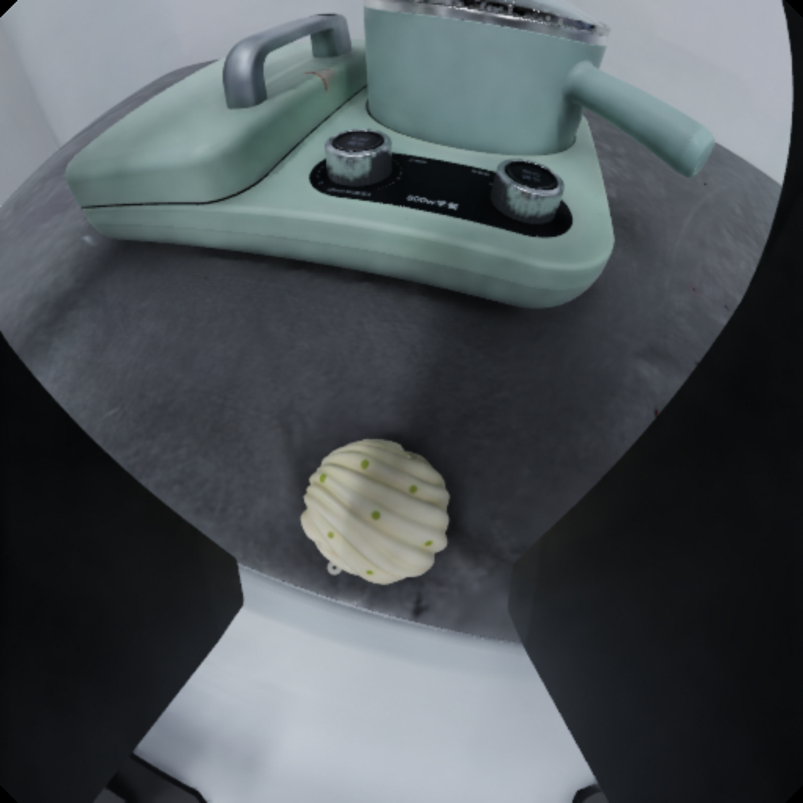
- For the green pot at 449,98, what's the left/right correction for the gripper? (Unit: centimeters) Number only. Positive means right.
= +3.2
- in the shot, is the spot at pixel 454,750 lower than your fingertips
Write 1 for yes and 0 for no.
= 1
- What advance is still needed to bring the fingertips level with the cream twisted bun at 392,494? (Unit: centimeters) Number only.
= 5.4
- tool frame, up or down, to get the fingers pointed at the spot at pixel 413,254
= up
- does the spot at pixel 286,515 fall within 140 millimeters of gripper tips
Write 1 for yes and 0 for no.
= 1
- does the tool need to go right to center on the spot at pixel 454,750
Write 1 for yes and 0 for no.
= 1
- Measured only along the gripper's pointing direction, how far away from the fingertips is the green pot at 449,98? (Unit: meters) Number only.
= 0.103
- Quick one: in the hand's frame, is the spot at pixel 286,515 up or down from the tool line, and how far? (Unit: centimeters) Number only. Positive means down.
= +1.7
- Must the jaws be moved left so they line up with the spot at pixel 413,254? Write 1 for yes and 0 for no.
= 0
